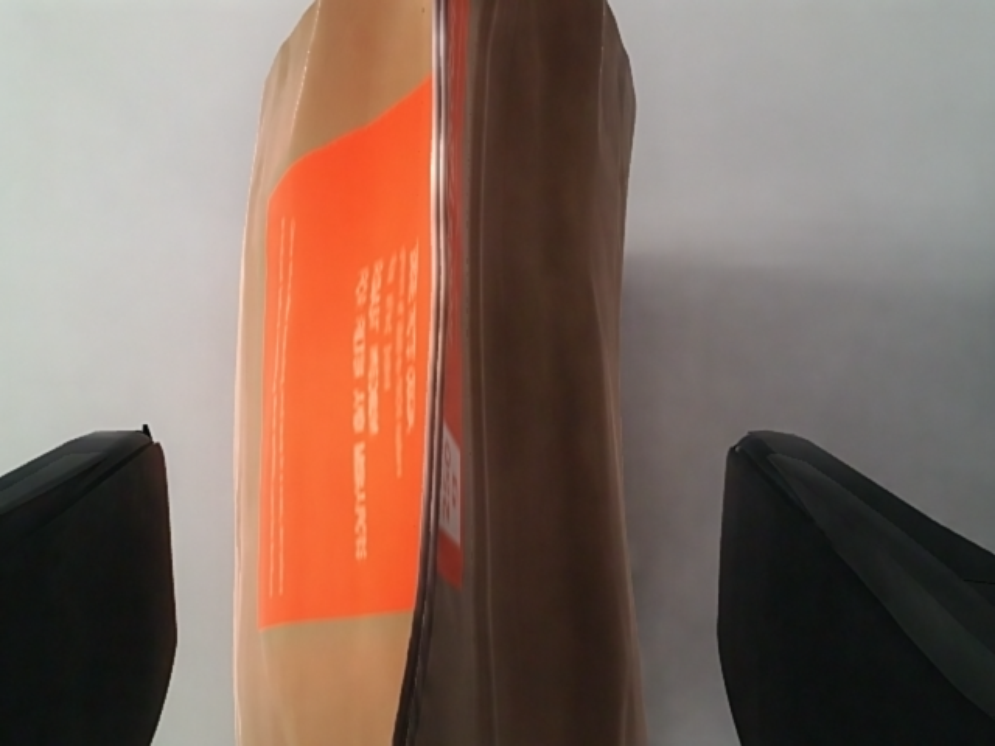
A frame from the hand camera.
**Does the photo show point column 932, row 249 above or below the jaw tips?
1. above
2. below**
1.

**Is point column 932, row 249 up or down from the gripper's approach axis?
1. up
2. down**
2.

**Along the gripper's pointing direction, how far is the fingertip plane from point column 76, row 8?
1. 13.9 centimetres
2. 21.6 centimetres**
2.

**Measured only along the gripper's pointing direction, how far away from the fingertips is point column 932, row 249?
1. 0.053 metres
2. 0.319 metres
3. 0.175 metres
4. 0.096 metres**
3.

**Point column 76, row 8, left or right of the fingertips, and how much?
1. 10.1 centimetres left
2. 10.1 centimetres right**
1.

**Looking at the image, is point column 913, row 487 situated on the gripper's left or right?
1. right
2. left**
1.

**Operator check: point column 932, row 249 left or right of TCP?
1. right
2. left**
1.

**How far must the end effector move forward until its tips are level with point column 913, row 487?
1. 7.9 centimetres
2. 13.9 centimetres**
2.

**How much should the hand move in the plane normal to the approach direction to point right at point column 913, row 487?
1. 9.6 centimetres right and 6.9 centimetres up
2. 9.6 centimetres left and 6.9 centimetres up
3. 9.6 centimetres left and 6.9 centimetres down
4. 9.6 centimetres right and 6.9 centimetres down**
4.

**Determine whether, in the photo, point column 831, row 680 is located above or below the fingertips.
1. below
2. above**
1.

